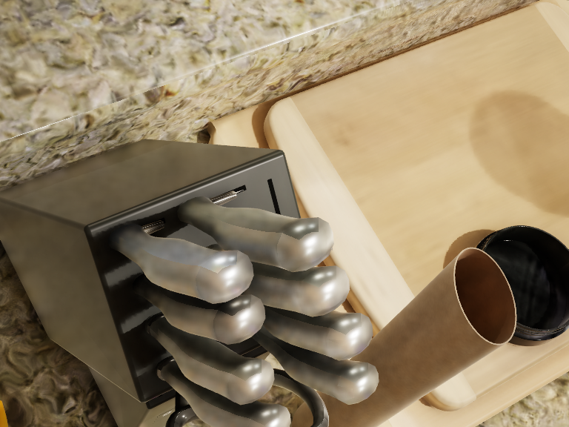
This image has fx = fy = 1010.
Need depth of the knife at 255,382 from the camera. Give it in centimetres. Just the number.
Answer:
47.2
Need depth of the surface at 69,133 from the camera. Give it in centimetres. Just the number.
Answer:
70.2
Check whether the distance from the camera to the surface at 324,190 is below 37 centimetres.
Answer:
no
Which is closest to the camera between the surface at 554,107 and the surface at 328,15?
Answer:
surface at 328,15
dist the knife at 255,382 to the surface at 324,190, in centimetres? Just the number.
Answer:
35.7
